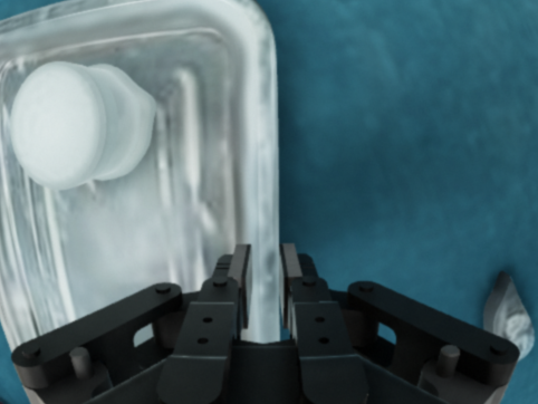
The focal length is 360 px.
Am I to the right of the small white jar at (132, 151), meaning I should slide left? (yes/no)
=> yes
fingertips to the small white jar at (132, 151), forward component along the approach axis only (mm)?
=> Around 12 millimetres to go.
